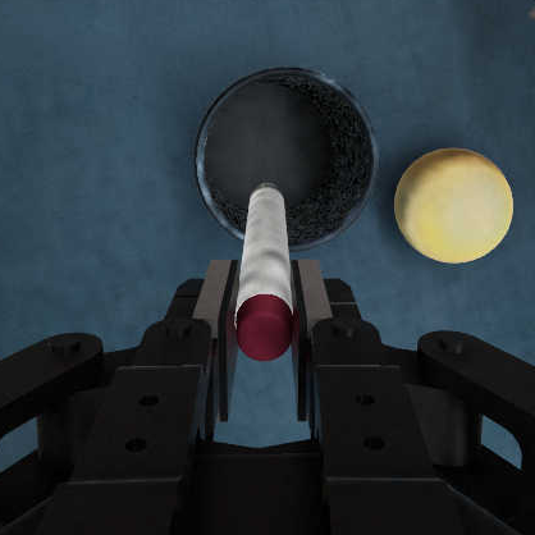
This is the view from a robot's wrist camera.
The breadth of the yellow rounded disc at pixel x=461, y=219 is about 6.4 cm.
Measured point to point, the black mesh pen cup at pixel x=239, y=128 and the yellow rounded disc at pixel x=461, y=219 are 13.6 cm apart.
